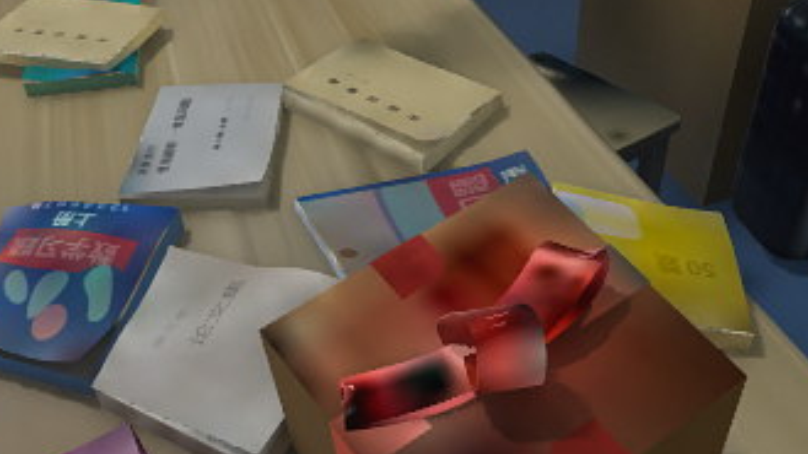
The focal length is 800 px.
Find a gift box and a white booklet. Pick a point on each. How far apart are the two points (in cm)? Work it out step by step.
Gift box: at (480, 415), depth ≈ 40.6 cm
White booklet: at (227, 121), depth ≈ 81.9 cm
Difference in the image plane ≈ 28.2 cm
Depth difference = 81.9 − 40.6 = 41.3 cm
Distance = √(difference in the image plane² + depth difference²) = √(28.2² + 41.3²) = 50.0 cm
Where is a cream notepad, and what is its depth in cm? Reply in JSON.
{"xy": [406, 109], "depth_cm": 80.2}
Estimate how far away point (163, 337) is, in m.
0.59
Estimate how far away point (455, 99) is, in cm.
81.0
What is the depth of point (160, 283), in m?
0.64
